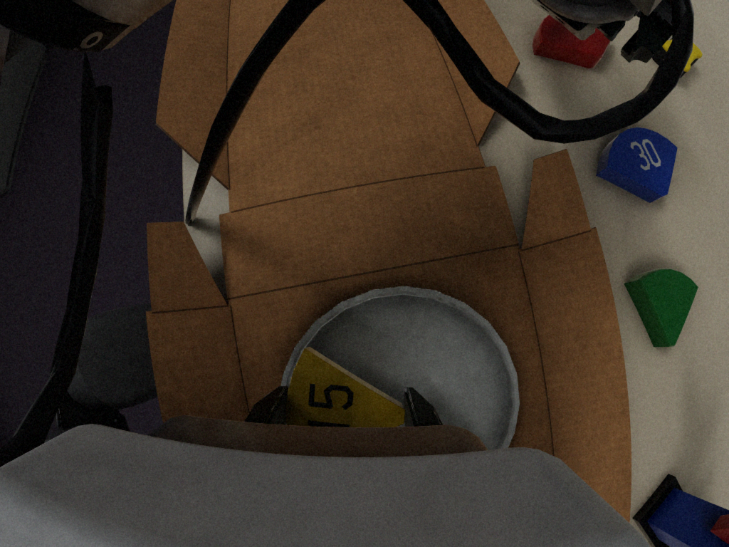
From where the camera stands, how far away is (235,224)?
0.601ft

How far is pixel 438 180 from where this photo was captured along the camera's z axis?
187 mm

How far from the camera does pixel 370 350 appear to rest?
0.17 meters

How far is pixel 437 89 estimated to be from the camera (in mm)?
197

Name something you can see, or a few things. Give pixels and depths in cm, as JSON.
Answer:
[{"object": "blue slice", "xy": [645, 166], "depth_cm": 17.5}, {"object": "green slice", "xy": [661, 294], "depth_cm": 16.2}]

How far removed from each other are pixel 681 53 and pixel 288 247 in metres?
0.18

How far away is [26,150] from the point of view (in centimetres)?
106.2

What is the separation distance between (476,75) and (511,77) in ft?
0.47

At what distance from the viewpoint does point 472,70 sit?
0.07 meters

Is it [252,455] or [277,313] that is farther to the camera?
[277,313]

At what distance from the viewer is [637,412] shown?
0.544 feet

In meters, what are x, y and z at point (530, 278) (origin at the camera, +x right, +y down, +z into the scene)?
(0.088, 0.002, 0.176)

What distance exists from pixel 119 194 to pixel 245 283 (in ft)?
3.83

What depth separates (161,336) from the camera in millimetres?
153

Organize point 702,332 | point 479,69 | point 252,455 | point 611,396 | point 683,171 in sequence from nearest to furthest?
point 252,455
point 479,69
point 611,396
point 702,332
point 683,171

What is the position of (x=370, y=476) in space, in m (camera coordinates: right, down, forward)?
(0.000, 0.013, 0.021)

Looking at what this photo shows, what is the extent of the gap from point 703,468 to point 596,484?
134mm

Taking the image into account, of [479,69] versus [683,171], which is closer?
[479,69]
